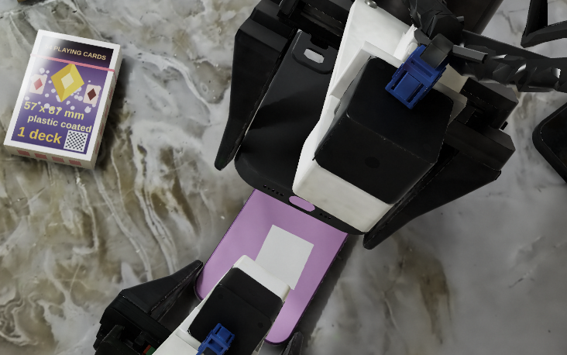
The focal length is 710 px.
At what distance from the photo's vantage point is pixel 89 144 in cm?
47.7

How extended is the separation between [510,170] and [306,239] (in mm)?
168

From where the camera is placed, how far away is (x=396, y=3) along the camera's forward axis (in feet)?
0.917

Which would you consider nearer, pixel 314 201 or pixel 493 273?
pixel 314 201

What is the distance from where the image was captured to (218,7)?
54.4 centimetres

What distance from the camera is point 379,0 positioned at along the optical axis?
28.3 centimetres

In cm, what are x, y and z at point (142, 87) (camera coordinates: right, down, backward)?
(-10.4, -6.6, -51.6)

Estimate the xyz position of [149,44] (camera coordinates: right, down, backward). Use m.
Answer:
(-0.101, -0.100, -0.527)

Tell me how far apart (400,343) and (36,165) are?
0.278 metres

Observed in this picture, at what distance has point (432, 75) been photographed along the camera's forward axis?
0.206 meters

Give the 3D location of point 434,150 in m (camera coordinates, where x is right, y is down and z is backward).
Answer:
(0.044, -0.008, -0.212)

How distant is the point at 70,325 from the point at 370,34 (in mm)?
299

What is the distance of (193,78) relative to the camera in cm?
52.3

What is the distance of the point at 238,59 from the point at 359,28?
56 millimetres

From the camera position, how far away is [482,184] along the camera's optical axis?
0.300 meters

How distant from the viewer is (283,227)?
1.587 feet

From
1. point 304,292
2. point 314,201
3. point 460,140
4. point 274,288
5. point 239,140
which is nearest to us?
point 314,201

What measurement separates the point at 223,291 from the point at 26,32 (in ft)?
0.992

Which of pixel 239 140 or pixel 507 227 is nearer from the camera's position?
pixel 239 140

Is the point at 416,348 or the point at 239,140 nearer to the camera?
the point at 239,140

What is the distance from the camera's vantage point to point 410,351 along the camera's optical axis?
0.485m

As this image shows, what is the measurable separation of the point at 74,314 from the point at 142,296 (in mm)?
87

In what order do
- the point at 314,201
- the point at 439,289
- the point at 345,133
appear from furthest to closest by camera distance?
the point at 439,289 → the point at 314,201 → the point at 345,133
